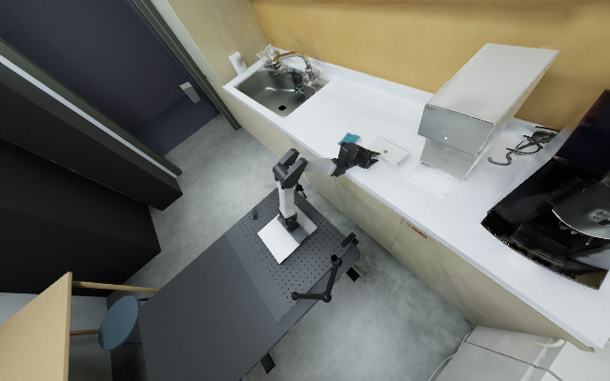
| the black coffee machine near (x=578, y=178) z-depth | 0.436 m |
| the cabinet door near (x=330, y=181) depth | 1.374 m |
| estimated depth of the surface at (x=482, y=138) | 0.528 m |
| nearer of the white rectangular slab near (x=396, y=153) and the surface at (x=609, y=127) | the surface at (x=609, y=127) |
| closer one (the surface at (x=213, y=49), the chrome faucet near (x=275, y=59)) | the chrome faucet near (x=275, y=59) |
